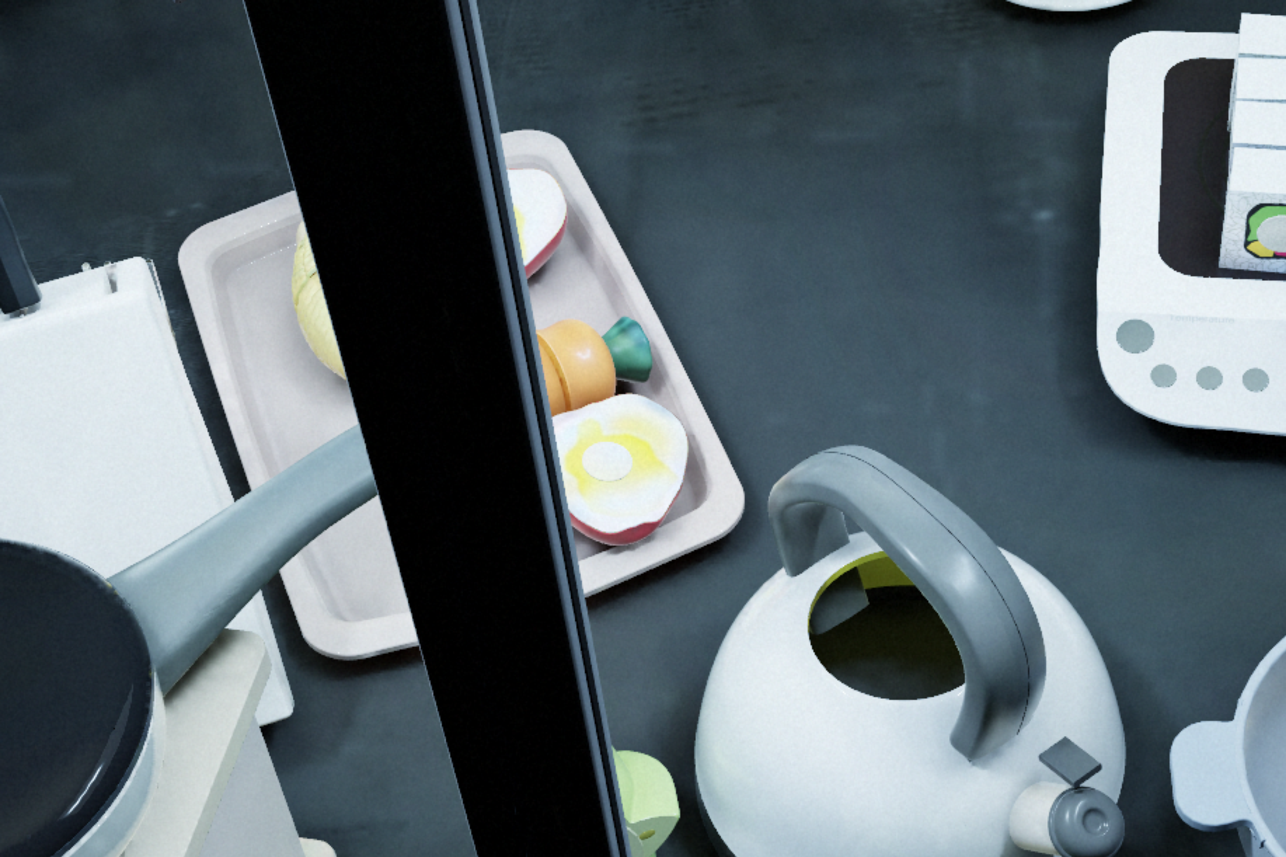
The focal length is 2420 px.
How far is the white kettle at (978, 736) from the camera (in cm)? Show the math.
Real span ≈ 12.0 cm
Endpoints: (719, 649), (1121, 784)
Span in pixels = √((1121 - 719)² + (784 - 649)²) = 424 px
Distance = focal length · real span / span in pixels = 2420 · 12.0 / 424 = 68.5 cm
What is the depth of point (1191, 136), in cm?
84.0
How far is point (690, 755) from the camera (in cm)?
73.0
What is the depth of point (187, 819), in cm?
59.6
